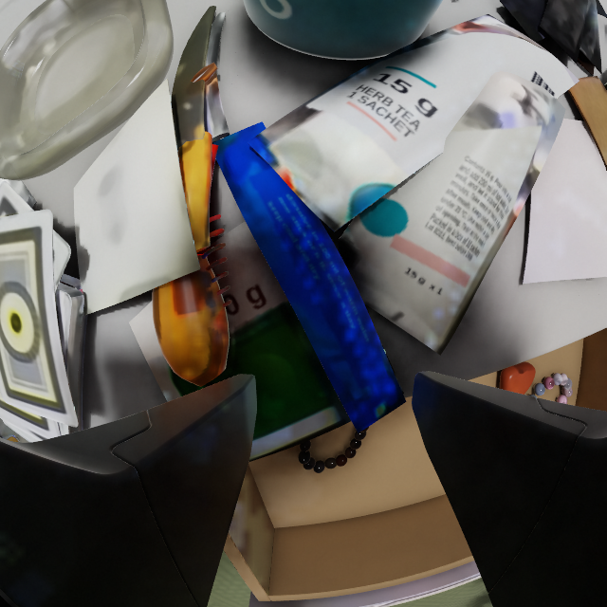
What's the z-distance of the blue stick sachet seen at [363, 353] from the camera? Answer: 92mm.
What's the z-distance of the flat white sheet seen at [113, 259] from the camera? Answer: 91mm.
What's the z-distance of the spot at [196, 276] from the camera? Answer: 90mm.
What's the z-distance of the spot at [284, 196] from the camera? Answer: 90mm.
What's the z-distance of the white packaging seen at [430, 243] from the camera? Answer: 89mm.
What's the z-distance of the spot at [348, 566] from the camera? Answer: 220mm.
